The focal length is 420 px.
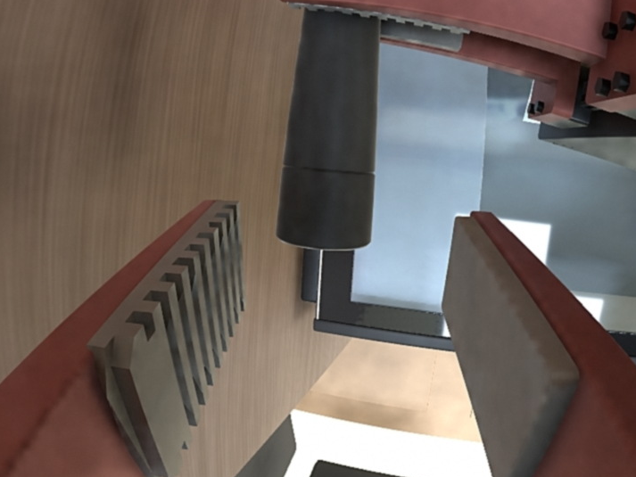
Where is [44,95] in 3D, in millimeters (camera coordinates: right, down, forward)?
(-75, -39, 94)

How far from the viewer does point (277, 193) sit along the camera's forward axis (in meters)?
0.252

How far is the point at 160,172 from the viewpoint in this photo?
5.85 inches

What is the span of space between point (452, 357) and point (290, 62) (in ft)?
4.323

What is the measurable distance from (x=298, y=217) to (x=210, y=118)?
0.104 m

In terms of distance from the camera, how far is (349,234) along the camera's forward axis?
0.093 metres

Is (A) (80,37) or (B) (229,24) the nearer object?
(A) (80,37)

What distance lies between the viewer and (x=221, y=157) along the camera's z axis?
0.188 m

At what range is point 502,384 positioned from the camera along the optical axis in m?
0.041

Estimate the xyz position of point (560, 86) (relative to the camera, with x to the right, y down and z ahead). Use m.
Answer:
(0.064, -0.041, 0.095)

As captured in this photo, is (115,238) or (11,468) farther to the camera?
(115,238)

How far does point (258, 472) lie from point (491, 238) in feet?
3.386

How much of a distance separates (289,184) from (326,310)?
7.98 inches

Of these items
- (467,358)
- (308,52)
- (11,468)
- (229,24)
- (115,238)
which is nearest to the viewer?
(11,468)

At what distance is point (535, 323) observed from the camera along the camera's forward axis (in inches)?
1.47

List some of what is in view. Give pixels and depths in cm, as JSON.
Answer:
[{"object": "black cylinder", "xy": [324, 86], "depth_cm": 8.7}]

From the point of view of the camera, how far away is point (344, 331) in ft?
0.931

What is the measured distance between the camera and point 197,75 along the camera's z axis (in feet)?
0.527
